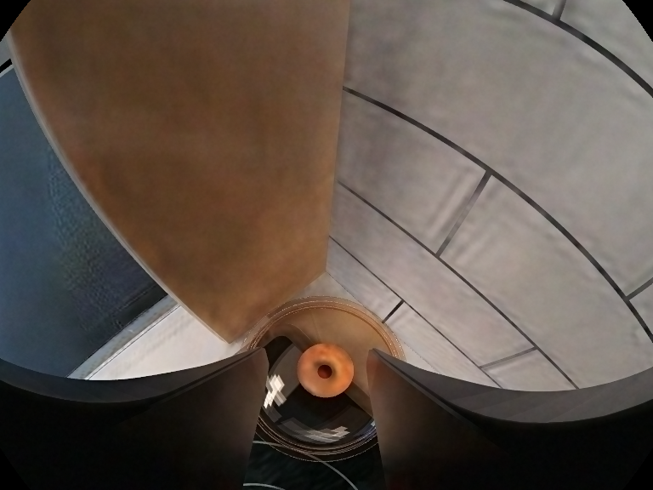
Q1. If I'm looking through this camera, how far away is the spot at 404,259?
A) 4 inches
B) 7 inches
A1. A)

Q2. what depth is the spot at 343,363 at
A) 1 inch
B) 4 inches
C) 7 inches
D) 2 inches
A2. B)

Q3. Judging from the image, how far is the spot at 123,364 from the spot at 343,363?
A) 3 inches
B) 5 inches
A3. B)

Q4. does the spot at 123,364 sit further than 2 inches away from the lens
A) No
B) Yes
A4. B)

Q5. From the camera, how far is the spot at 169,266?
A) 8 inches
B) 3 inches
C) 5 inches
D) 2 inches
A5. B)

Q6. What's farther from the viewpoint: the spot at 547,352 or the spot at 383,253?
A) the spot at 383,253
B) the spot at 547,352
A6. A)

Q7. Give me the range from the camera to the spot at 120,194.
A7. 2 inches

